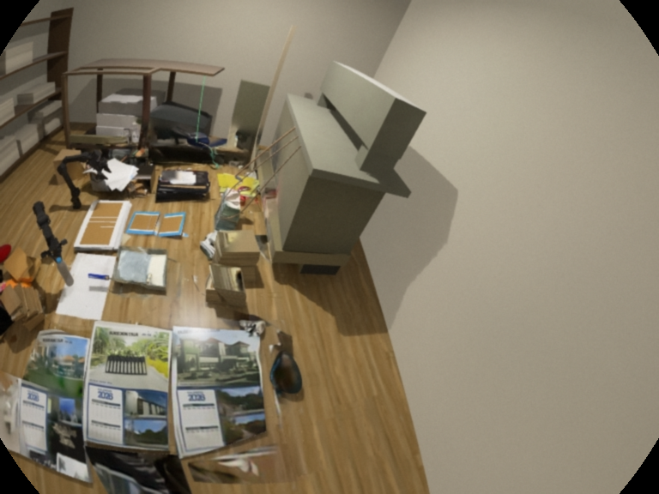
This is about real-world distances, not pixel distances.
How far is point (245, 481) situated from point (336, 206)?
59.57 inches

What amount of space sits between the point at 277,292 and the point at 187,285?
0.586 m

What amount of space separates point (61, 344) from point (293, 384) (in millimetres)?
1314

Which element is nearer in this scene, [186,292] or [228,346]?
[228,346]

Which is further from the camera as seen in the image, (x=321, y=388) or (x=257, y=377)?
(x=321, y=388)

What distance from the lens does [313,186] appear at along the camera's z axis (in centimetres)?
131.9

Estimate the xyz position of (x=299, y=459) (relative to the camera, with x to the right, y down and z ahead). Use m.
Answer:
(-0.145, 1.042, 0.988)

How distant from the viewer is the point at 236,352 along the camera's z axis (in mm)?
1261

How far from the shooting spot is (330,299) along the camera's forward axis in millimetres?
1793

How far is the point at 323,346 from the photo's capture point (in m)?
1.517

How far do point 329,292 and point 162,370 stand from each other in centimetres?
119.4

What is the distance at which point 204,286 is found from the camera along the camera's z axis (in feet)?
4.874

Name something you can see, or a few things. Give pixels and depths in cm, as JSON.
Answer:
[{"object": "black box", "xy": [196, 179], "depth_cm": 197.5}, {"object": "grey tray", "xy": [135, 258], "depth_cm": 133.5}]

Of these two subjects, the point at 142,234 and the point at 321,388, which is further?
the point at 142,234

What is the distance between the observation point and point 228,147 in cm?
234.2

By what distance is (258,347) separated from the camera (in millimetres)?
1328

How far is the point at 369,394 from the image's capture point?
1.375 meters

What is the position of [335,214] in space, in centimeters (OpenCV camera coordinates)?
(3.7, -18.5, 150.4)
